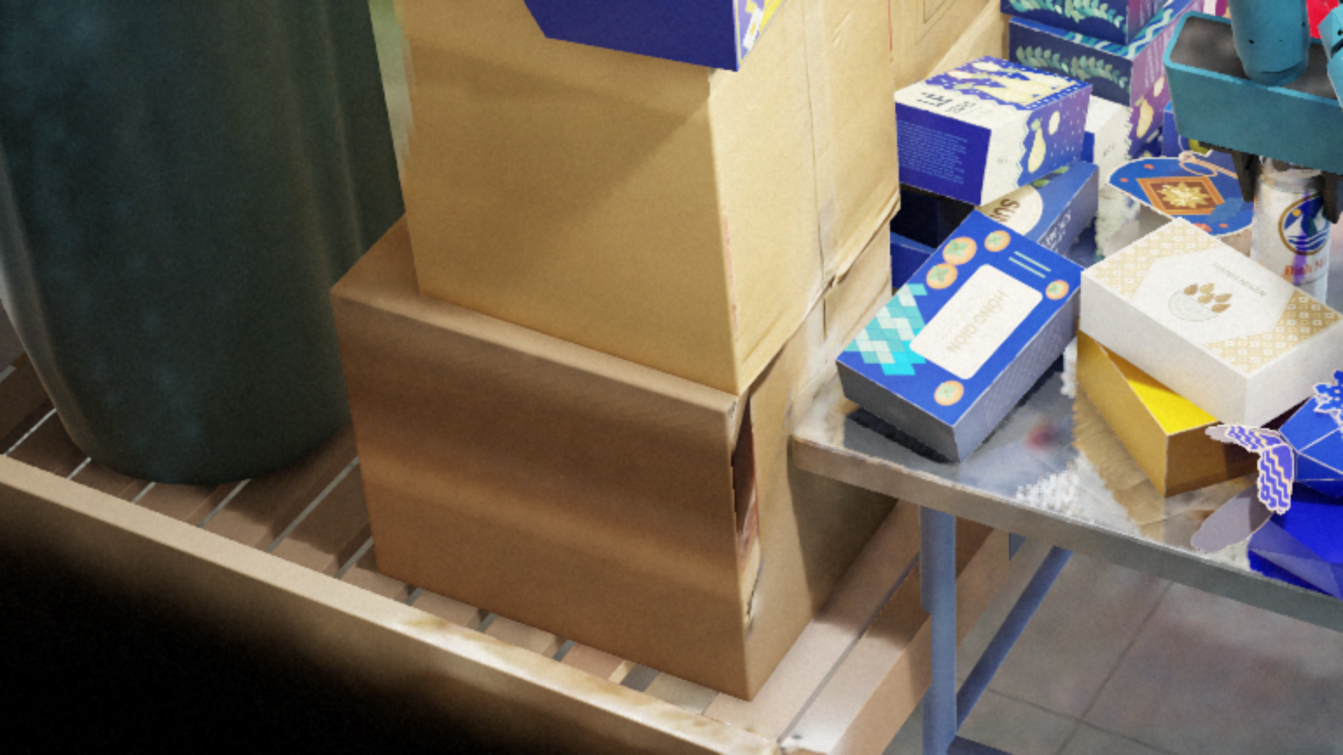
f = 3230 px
A grasp on the blue box @ <969, 371> requires a jaw opening of about 0.11 m.
The maximum extent of the blue box @ <969, 371> is roughly 0.17 m.
Between the blue faceted box @ <1303, 458> and the blue box @ <969, 371>, the distance is 0.25 m.
The vector from the yellow box @ <1162, 450> to the white box @ <1169, 278> has a length of 0.12 m.
